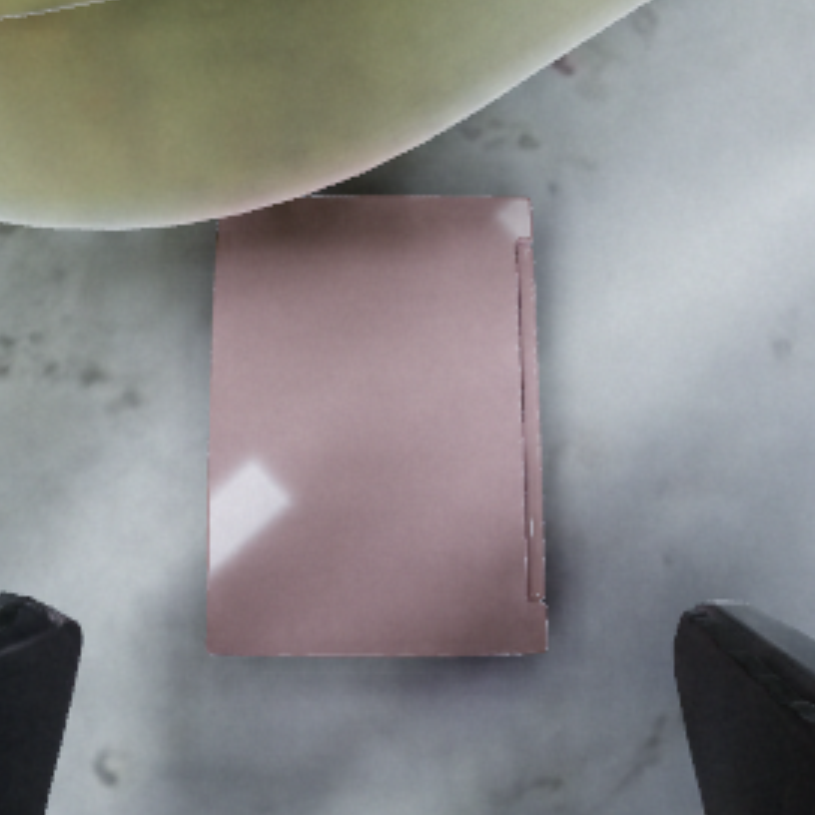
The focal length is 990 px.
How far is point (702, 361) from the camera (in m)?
0.167
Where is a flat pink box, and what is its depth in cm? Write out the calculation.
Pixel: (426, 411)
Endpoints: (377, 194), (377, 655)
Span in pixels = 655 - 194 = 461 px
Physical span: about 7.3 cm
Distance = focal length * physical span / span in pixels = 990 * 7.3 / 461 = 15.7 cm
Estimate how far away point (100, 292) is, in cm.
16.8
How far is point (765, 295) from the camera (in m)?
0.170
